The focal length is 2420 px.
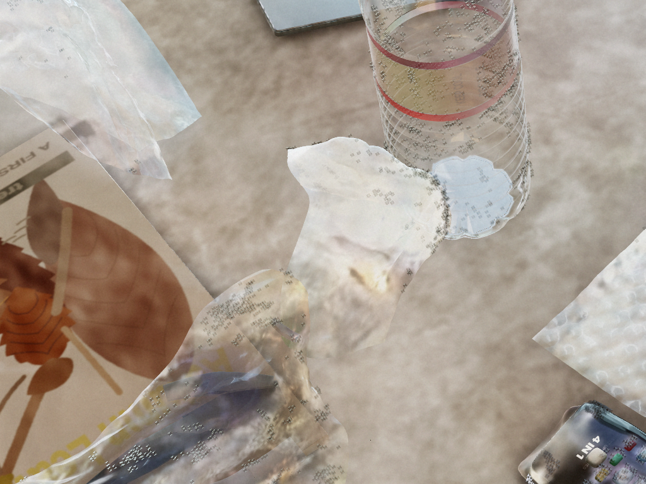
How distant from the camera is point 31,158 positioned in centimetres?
116.1

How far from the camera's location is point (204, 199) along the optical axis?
114.3 cm

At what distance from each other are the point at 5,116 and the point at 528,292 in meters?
0.279

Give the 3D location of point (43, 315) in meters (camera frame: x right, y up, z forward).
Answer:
(-0.128, -0.034, 1.106)

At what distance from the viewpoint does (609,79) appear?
115.7cm

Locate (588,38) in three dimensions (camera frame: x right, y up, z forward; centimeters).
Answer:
(12.9, 9.9, 117.3)

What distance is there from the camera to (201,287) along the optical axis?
1.104 meters

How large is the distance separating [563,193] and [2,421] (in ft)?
0.909

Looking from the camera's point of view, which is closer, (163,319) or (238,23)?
(163,319)

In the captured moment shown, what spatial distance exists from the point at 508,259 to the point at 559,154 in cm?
6.4

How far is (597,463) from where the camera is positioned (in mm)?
999

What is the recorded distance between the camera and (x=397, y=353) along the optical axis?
1.079m

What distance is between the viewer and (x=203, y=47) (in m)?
1.198

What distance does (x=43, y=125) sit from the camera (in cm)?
118.1

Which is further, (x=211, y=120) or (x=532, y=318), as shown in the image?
(x=211, y=120)

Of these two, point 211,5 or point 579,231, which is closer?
point 579,231

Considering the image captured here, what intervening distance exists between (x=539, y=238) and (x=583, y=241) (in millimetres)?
20
